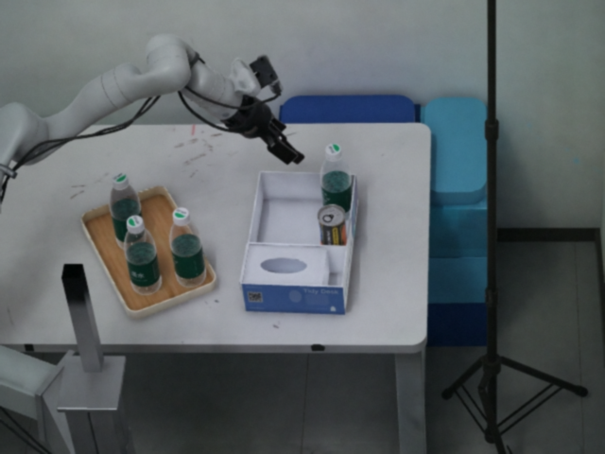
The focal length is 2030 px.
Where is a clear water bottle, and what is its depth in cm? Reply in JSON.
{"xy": [144, 253], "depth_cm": 387.2}
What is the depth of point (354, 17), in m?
4.22
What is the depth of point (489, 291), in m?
3.93
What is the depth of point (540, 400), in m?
4.39
